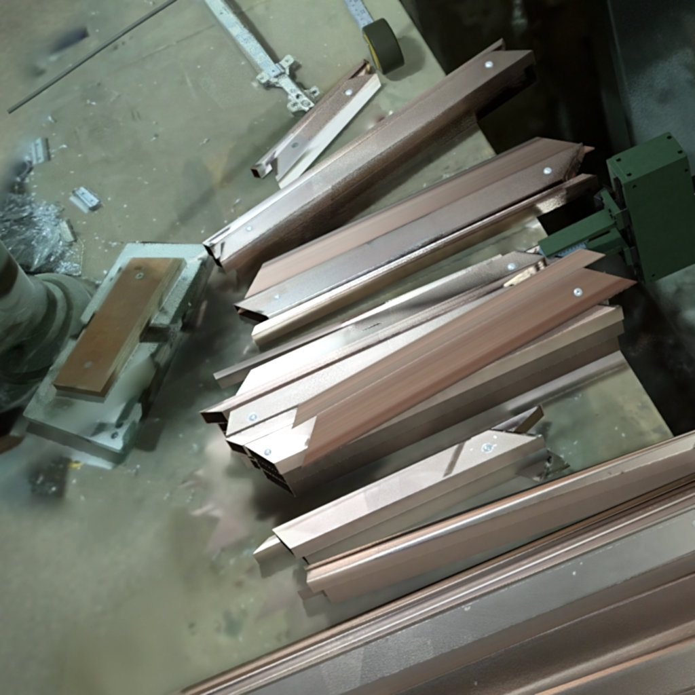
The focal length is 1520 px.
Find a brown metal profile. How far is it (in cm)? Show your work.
Pixel: (446, 194)
Edges: (253, 280), (557, 140)
Span in pixels = √((557 − 253)² + (280 − 140)²) = 335 px
Real span ≈ 37.3 cm
Distance from the camera = focal length × real span ÷ span in pixels = 1520 × 37.3 ÷ 335 = 169.2 cm
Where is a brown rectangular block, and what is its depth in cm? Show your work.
Pixel: (91, 369)
Edges: (74, 392), (158, 257)
Span in pixels = √((158 − 74)² + (392 − 257)²) = 159 px
Real span ≈ 18.8 cm
Distance from the camera = focal length × real span ÷ span in pixels = 1520 × 18.8 ÷ 159 = 179.7 cm
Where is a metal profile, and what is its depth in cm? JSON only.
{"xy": [218, 417], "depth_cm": 157.1}
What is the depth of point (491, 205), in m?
1.660
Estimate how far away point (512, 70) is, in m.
1.746
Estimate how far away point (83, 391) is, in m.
1.665
